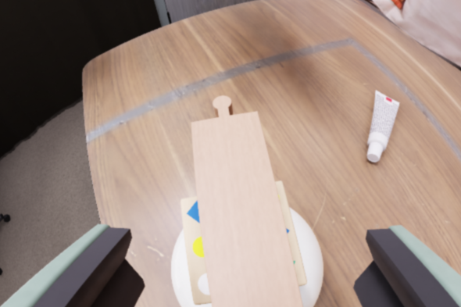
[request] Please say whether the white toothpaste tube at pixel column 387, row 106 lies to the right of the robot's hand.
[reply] yes
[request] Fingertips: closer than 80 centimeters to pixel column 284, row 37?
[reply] yes
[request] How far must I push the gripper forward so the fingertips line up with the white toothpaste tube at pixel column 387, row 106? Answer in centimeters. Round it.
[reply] That'd be 25 centimeters.
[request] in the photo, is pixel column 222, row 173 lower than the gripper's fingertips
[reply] No.
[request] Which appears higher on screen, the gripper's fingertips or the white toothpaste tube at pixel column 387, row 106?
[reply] In the picture, the white toothpaste tube at pixel column 387, row 106 appears higher than the gripper's fingertips.
